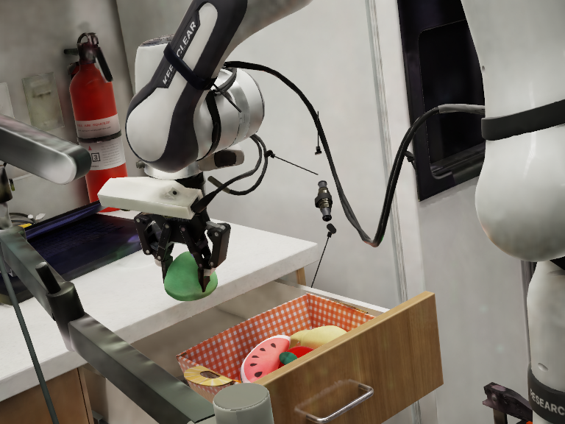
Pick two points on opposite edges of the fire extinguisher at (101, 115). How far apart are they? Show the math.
Real size ~ 8.5 cm
Edge pixels: (75, 119), (117, 113)
Size in the image = sqrt((117 - 75)**2 + (119 - 113)**2) = 42 px
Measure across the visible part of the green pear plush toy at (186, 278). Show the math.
Real size ~ 6.7 cm
Edge pixels: (170, 266), (208, 295)
Size in the image = sqrt((208 - 170)**2 + (295 - 266)**2) = 48 px
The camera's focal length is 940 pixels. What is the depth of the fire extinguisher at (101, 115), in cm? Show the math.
Depth = focal length * real size / size in the image = 940 * 8.5 / 42 = 190.2 cm
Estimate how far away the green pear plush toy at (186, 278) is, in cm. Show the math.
Depth = focal length * real size / size in the image = 940 * 6.7 / 48 = 131.2 cm
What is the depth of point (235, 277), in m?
1.468
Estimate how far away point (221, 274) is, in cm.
148.8
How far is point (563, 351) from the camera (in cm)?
84.9
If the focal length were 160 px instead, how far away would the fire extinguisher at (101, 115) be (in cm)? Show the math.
Depth = focal length * real size / size in the image = 160 * 8.5 / 42 = 32.4 cm
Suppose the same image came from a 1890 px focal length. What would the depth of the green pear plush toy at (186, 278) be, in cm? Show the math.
Depth = focal length * real size / size in the image = 1890 * 6.7 / 48 = 263.8 cm
